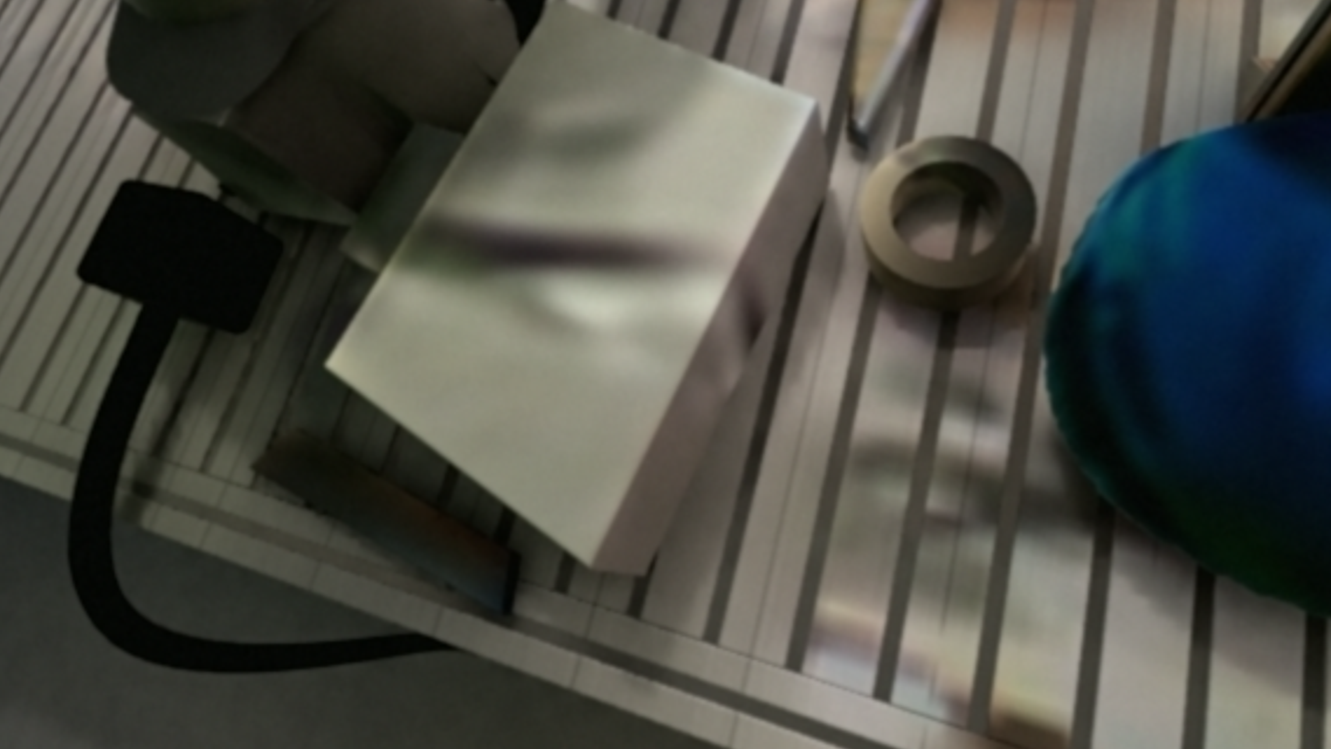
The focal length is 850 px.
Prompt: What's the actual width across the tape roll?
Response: I'd say 9.1 centimeters.

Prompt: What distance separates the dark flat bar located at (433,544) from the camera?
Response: Depth: 49.8 centimeters.

